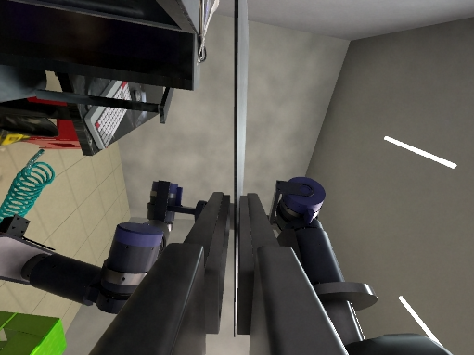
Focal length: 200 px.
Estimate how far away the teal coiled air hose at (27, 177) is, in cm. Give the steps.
Real span ≈ 8.0 cm
Edges: (20, 171), (41, 189)
Span in pixels = √((41 - 20)² + (189 - 171)²) = 28 px
Depth = focal length · real span / span in pixels = 200 · 8.0 / 28 = 57.1 cm
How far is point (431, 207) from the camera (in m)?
1.42
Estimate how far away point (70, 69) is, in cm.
39.4
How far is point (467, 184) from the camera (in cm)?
123.2
